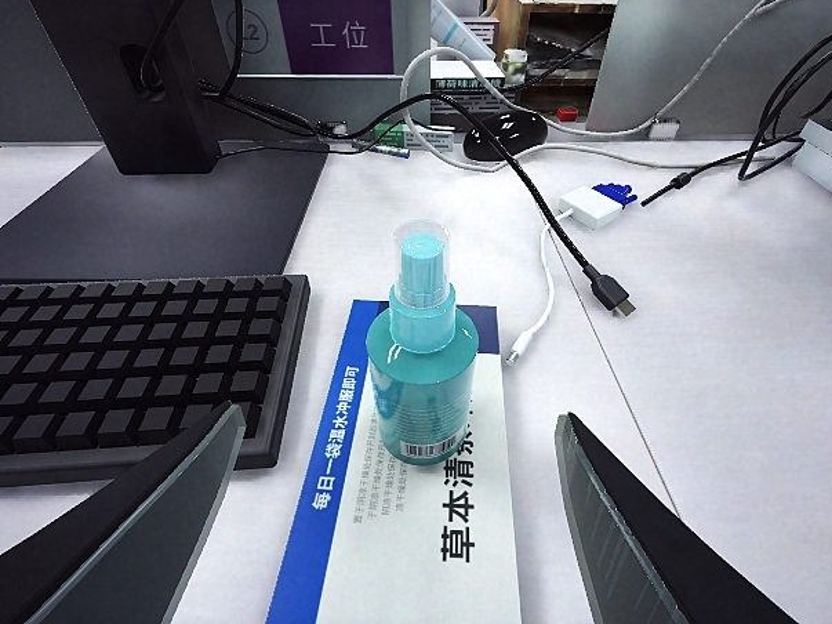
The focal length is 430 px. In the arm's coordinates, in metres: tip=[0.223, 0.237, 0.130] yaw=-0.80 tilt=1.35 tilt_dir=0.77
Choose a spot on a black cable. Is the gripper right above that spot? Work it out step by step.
Black cable: at (621, 304)
Where the gripper would land: (410, 552)
Gap right in the picture ≈ 0.143 m
Gap up in the picture ≈ 0.172 m
Picture right, in the arm's axes = (cos(yaw), sin(yaw)) = (cos(-0.80), sin(-0.80)) = (0.697, -0.717)
Picture up, in the arm's axes = (-sin(yaw), cos(yaw)) = (0.717, 0.697)
Move = gap right × picture right + gap up × picture up = 0.143 × (0.697, -0.717) + 0.172 × (0.717, 0.697) = (0.223, 0.017) m
Target = tip + move = (0.223, 0.237) + (0.223, 0.017) = (0.446, 0.254) m
Distance to move = √(0.223² + 0.017²) = 0.224 m
Lined up (within 0.02 m)? 0.224 ≥ 0.02, so no
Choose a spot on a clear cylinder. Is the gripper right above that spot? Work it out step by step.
Clear cylinder: at (416, 257)
Where the gripper would land: (410, 552)
Gap right in the picture ≈ 0.001 m
Gap up in the picture ≈ 0.051 m
Picture right, in the arm's axes = (cos(yaw), sin(yaw)) = (cos(-0.80), sin(-0.80)) = (0.697, -0.717)
Picture up, in the arm's axes = (-sin(yaw), cos(yaw)) = (0.717, 0.697)
Move = gap right × picture right + gap up × picture up = 0.001 × (0.697, -0.717) + 0.051 × (0.717, 0.697) = (0.037, 0.035) m
Target = tip + move = (0.223, 0.237) + (0.037, 0.035) = (0.260, 0.272) m
Distance to move = √(0.037² + 0.035²) = 0.051 m
Lined up (within 0.02 m)? 0.051 ≥ 0.02, so no
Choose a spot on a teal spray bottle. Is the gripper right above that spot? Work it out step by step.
Teal spray bottle: at (424, 428)
Where the gripper would land: (410, 552)
Gap right in the picture ≈ 0.004 m
Gap up in the picture ≈ 0.037 m
Picture right, in the arm's axes = (cos(yaw), sin(yaw)) = (cos(-0.80), sin(-0.80)) = (0.697, -0.717)
Picture up, in the arm's axes = (-sin(yaw), cos(yaw)) = (0.717, 0.697)
Move = gap right × picture right + gap up × picture up = 0.004 × (0.697, -0.717) + 0.037 × (0.717, 0.697) = (0.029, 0.023) m
Target = tip + move = (0.223, 0.237) + (0.029, 0.023) = (0.252, 0.260) m
Distance to move = √(0.029² + 0.023²) = 0.037 m
Lined up (within 0.02 m)? 0.037 ≥ 0.02, so no
